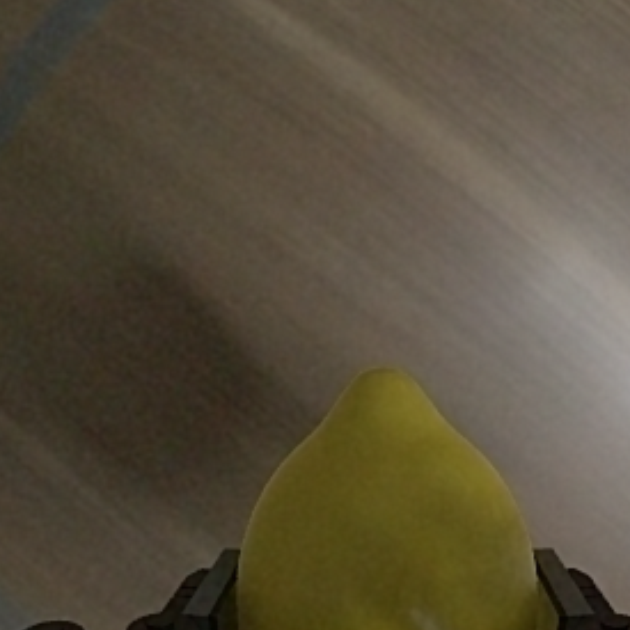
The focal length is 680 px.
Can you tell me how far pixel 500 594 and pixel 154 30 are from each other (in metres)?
0.226

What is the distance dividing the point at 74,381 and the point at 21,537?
0.069 meters

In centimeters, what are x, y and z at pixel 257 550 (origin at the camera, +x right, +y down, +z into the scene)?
(-1.1, 4.2, 11.8)

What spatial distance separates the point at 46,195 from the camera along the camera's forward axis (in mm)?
245

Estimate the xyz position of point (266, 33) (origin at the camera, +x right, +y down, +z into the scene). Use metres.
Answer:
(-0.019, -0.104, 0.237)

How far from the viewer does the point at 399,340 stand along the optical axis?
0.233 metres

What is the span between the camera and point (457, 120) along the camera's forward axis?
23.1cm

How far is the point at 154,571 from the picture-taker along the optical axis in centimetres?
24.3

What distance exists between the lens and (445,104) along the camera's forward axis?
0.759 feet

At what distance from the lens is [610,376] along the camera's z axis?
0.742 ft

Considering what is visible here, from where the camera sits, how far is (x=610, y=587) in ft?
0.742

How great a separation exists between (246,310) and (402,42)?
0.111m

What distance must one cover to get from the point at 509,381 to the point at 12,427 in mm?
189

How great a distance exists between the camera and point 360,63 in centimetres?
23.4
